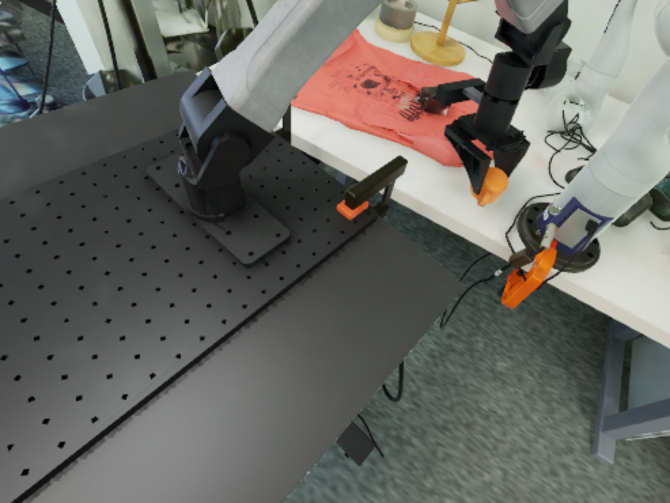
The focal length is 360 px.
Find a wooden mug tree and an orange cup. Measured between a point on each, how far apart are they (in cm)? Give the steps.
Wooden mug tree: pixel (430, 50), depth ≈ 99.4 cm
Orange cup: pixel (491, 195), depth ≈ 61.5 cm
Gap in the image plane ≈ 45.4 cm
Depth gap = 99.4 − 61.5 = 37.9 cm
Distance = √(gap in the image plane² + depth gap²) = √(45.4² + 37.9²) = 59.1 cm
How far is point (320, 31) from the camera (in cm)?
32.3
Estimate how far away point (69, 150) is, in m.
0.49
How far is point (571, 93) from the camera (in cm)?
88.2
